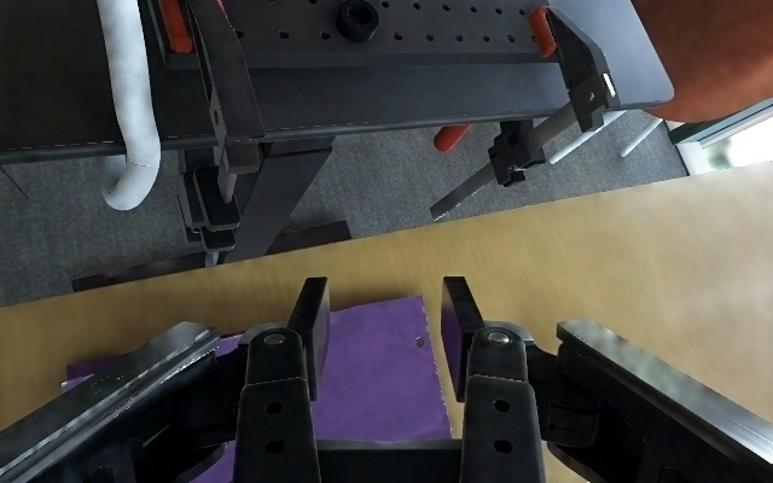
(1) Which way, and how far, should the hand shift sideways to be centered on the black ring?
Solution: left: 0.9 inches
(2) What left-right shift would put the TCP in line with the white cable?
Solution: left: 4.3 inches
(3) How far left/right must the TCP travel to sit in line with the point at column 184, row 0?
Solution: left: 3.9 inches
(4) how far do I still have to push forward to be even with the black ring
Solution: about 5.8 inches
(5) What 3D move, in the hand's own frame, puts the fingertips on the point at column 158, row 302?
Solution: left: 5.8 inches, then down: 2.4 inches, then forward: 4.9 inches
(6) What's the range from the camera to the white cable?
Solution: about 7.2 inches
